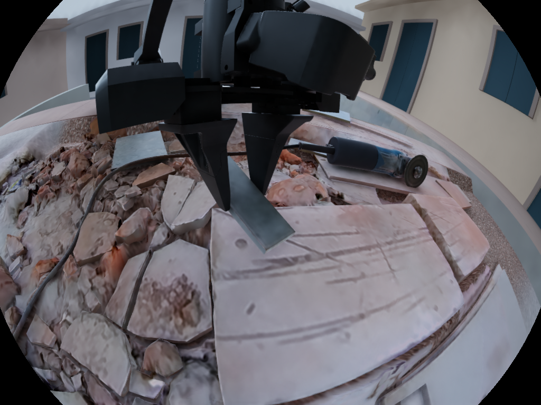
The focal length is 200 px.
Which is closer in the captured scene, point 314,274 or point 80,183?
point 314,274

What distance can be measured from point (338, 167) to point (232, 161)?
272 mm

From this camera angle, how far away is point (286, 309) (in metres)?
0.14

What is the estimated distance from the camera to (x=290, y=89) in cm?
14.8

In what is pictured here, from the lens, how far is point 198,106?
88 millimetres

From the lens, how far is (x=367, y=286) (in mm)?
162

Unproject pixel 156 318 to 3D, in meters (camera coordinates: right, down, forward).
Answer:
(-0.109, 0.111, 0.146)

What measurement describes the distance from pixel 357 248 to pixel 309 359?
12.6cm

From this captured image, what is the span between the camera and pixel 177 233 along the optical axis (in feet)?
0.74

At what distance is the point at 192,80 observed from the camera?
93mm

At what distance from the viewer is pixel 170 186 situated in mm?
259

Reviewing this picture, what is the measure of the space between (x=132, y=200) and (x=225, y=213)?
5.67 inches

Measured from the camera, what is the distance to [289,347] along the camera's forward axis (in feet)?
0.38

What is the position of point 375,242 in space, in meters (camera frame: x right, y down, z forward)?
(0.123, 0.047, 0.209)

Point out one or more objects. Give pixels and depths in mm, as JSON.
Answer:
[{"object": "narrow grey offcut", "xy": [260, 233], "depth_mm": 141}, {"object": "teal angle grinder", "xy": [338, 150], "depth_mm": 358}]

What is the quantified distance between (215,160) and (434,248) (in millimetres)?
310

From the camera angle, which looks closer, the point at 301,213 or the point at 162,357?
the point at 162,357

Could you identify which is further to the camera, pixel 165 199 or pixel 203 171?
pixel 165 199
